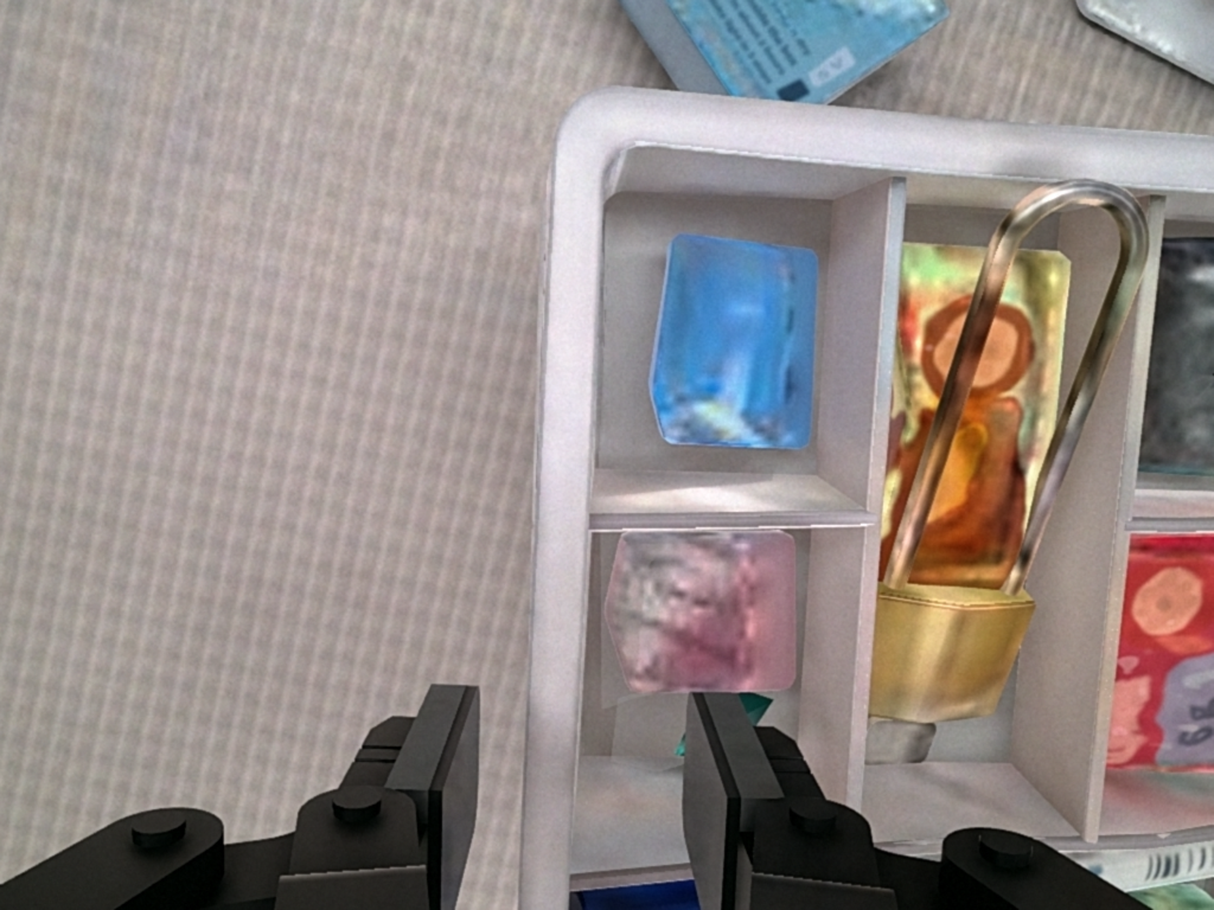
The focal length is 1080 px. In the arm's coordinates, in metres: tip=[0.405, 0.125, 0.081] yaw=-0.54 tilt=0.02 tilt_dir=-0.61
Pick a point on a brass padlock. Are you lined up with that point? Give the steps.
Brass padlock: pixel (911, 683)
Going straight down, the gripper lands at: (579, 706)
Offset right in the image ≈ 0.063 m
Offset up in the image ≈ -0.004 m
Image right, in the arm's axes = (cos(yaw), sin(yaw)) = (cos(-0.54), sin(-0.54)) = (0.858, -0.514)
Image up, in the arm's axes = (-sin(yaw), cos(yaw)) = (0.514, 0.858)
Move = offset right × image right + offset up × image up = 0.063 × (0.858, -0.514) + (-0.004) × (0.514, 0.858) = (0.052, -0.036) m
Target = tip + move = (0.405, 0.125) + (0.052, -0.036) = (0.457, 0.089) m
Length of the move = √(0.052² + (-0.036)²) = 0.063 m
Lined up (within 0.02 m)? 0.063 ≥ 0.02, so no
